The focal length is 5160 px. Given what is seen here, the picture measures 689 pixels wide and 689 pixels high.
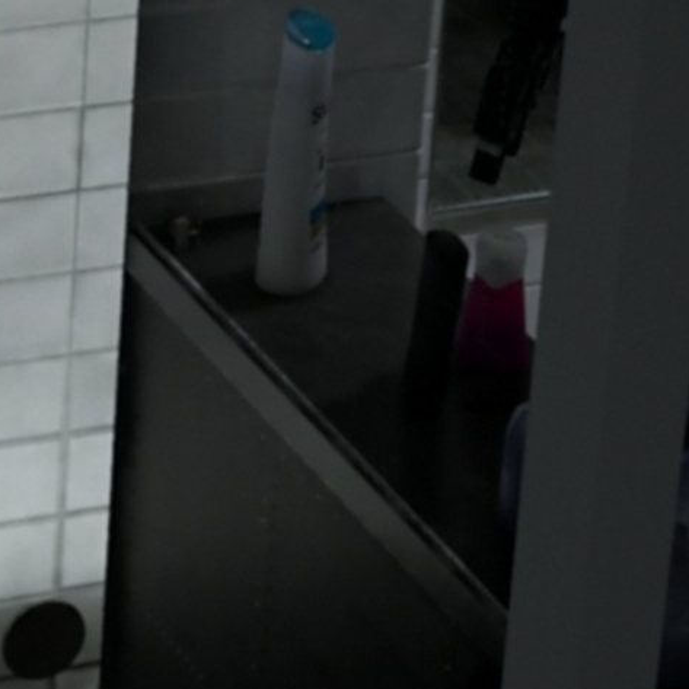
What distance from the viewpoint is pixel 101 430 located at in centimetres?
427.2

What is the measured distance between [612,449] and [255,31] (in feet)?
2.959

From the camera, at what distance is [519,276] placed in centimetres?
380.6

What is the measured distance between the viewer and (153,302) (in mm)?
3999

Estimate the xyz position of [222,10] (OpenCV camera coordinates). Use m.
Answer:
(-0.094, -0.256, 3.960)

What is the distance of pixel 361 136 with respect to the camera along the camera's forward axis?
4.068 m

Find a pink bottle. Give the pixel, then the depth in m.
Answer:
(509,309), 3.811 m

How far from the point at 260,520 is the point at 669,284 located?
0.801 m

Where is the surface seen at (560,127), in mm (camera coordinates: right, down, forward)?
(132, -133, 3148)

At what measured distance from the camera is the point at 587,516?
3.187 meters

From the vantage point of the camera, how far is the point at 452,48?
213.00 inches

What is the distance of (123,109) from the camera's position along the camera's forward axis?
163.20 inches

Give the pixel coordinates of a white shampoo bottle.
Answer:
[299, 165]

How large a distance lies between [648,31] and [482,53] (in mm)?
2395

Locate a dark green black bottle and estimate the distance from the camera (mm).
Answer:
(436,277), 3711 mm

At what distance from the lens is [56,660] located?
14.280ft
